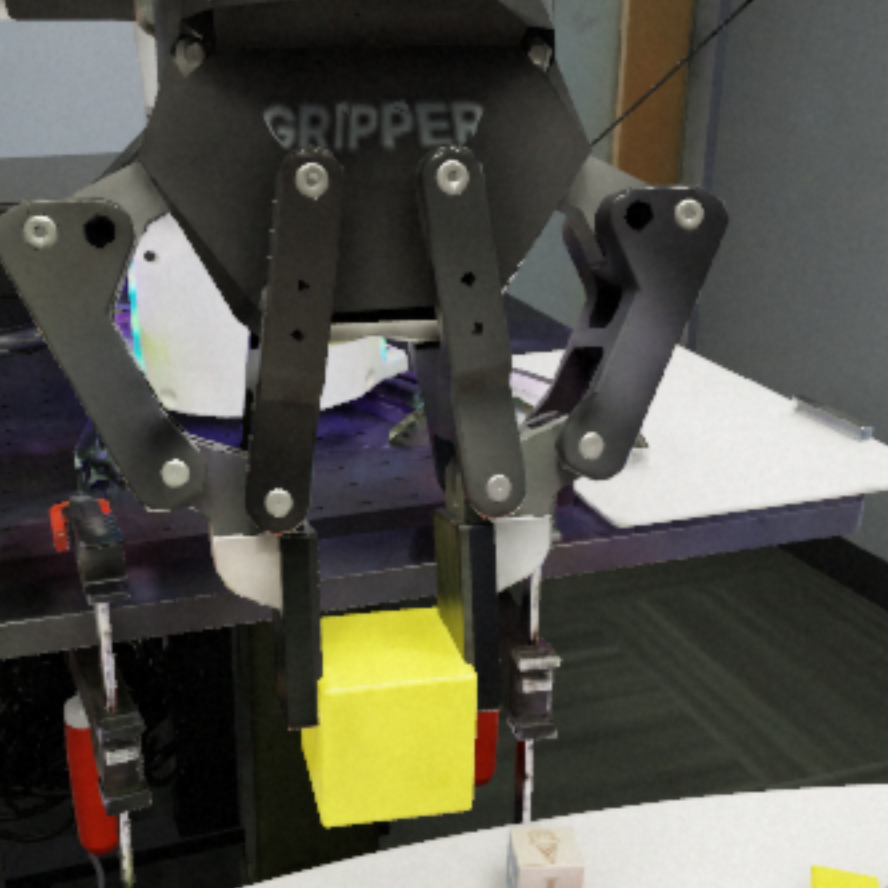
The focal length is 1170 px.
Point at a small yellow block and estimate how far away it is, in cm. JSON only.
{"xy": [380, 665], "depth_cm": 22.3}
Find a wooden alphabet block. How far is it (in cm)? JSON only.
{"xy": [545, 878], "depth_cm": 52.5}
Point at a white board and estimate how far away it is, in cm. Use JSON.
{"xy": [756, 433], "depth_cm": 70.0}
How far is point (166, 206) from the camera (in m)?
0.21
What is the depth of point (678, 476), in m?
0.64
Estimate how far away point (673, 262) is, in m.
0.22
